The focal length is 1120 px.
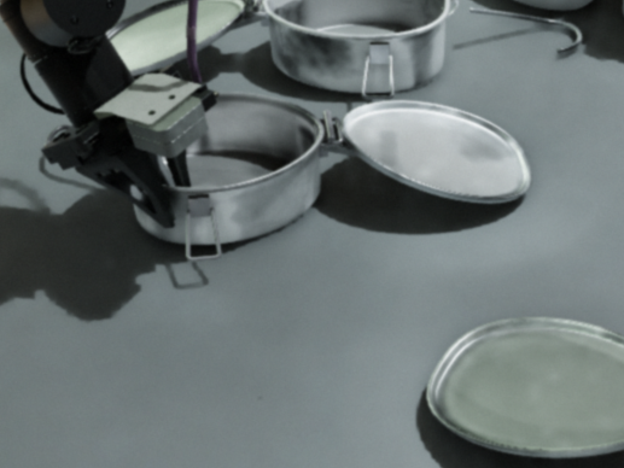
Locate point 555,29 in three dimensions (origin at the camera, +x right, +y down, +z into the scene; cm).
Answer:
(22.7, -19.2, 106.5)

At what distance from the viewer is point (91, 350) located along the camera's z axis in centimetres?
80.6

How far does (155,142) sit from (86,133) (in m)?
0.06

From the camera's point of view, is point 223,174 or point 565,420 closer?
point 565,420

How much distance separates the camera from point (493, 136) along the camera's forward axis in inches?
36.73

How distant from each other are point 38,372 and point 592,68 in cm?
55.2

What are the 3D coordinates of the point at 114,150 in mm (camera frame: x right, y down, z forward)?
(-138, -58, 777)

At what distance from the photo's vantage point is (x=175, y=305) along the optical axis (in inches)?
32.79

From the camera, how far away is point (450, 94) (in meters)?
1.00

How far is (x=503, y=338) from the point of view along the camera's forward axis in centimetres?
77.2

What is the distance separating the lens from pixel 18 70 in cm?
106.6

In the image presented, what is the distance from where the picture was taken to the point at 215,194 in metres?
0.83

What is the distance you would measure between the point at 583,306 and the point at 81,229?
387 mm

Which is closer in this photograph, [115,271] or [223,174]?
[115,271]

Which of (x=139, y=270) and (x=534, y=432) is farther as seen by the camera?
(x=139, y=270)

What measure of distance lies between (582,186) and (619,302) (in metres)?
0.12

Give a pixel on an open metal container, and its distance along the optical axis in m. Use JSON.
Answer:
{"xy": [270, 169], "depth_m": 0.926}

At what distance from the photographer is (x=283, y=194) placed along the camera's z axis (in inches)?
33.82
